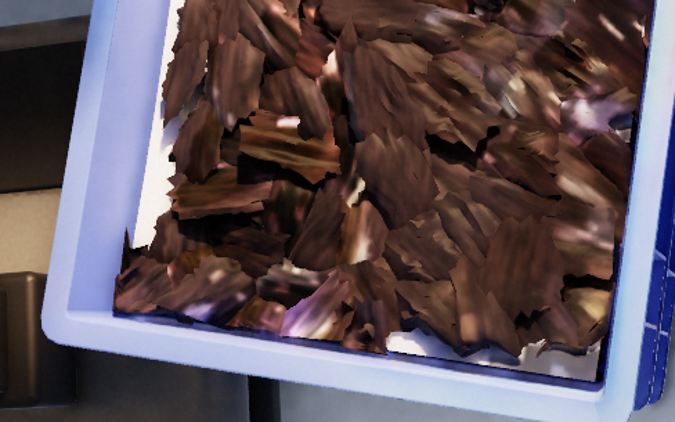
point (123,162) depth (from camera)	990 millimeters
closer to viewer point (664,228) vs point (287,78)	point (287,78)
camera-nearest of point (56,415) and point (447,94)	point (447,94)
